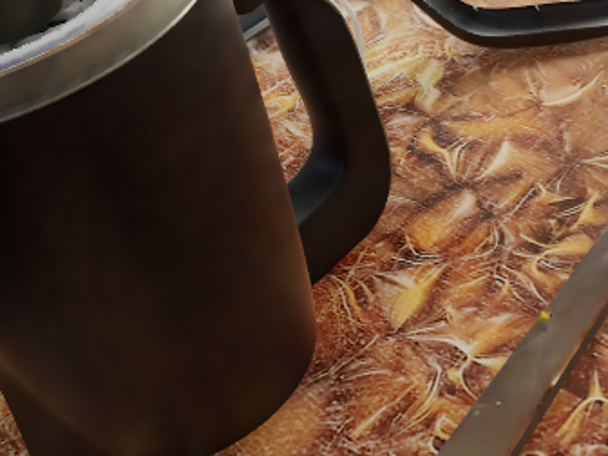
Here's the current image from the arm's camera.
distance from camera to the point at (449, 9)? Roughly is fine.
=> 64 cm
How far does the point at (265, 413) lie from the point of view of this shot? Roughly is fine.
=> 48 cm
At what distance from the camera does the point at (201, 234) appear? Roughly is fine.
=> 41 cm
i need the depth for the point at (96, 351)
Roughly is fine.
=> 42 cm
